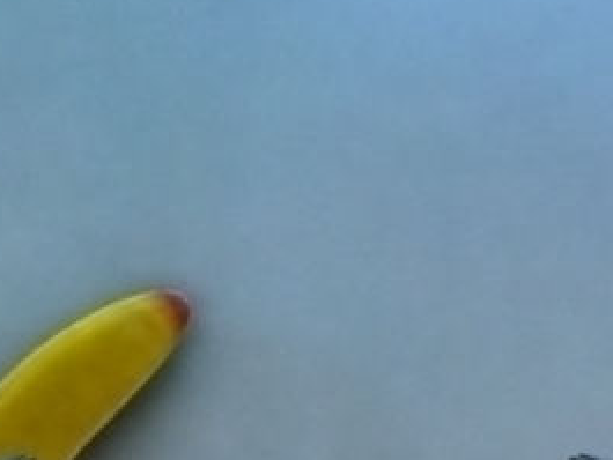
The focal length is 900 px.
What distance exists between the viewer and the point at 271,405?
31.6 cm

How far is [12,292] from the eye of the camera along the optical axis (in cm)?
33.7

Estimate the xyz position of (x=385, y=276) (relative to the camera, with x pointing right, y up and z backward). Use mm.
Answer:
(29, -18, -340)

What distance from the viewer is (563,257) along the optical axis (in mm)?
343

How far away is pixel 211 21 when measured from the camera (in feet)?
1.30

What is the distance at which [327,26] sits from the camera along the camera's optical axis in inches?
15.57

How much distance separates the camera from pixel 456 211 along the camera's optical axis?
35.3 cm

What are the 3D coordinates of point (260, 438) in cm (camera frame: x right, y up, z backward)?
(-1.6, -7.3, -31.0)

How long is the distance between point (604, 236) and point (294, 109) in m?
0.13

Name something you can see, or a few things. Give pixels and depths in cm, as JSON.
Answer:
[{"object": "banana", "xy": [49, 426], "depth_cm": 27.7}]

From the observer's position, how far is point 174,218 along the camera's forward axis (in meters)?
0.35

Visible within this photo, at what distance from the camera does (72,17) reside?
398mm
